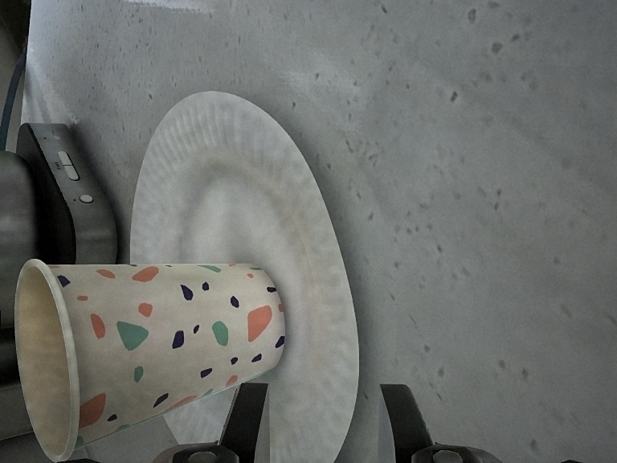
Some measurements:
[request] Tell me which way, left or right, the TCP should go for the speckled paper cup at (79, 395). Answer in a sentence.
[reply] The speckled paper cup is positioned to the gripper's left.
[request] In the tool frame, what's the up-or-down component of the offset to the spot at (536, 71) from the tool axis? Answer in a sentence.
[reply] In the tool frame, the up-or-down offset from the tool line to the spot at (536, 71) is 9cm up.
[request] How far does the spot at (559, 283) sit from the gripper fingertips? Answer in a sentence.
[reply] Distance from the claw tips to the spot at (559, 283) is estimated at 10cm.
[request] Along the direction of approach, how far does the speckled paper cup lie ahead of the tips? Answer in a sentence.
[reply] In the pointing direction, the distance still to close between the jaws and the speckled paper cup is 9cm.
[request] Is the spot at (536, 71) still farther away than 5cm along the line the tool tip is pointing?
[reply] yes
